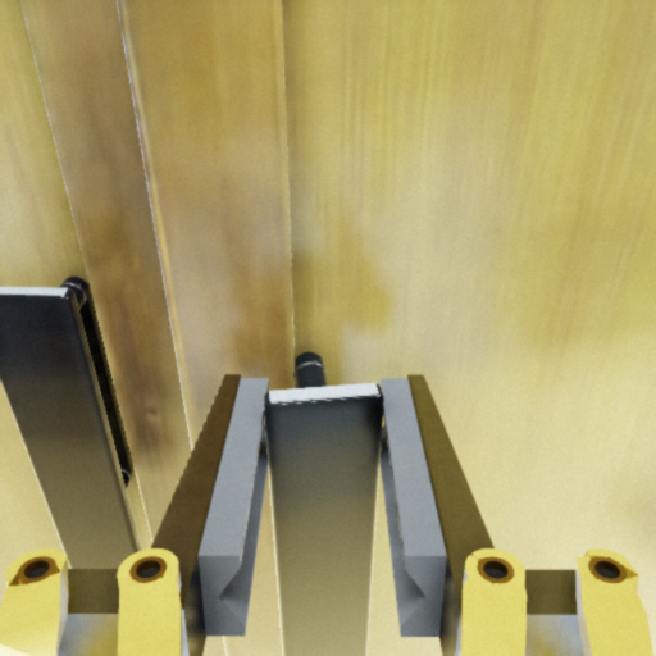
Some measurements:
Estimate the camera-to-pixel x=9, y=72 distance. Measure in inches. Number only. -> 7.7
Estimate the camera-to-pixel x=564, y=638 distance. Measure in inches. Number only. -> 4.4
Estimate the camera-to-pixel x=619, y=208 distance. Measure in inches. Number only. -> 7.3
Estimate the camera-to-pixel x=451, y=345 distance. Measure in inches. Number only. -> 8.2
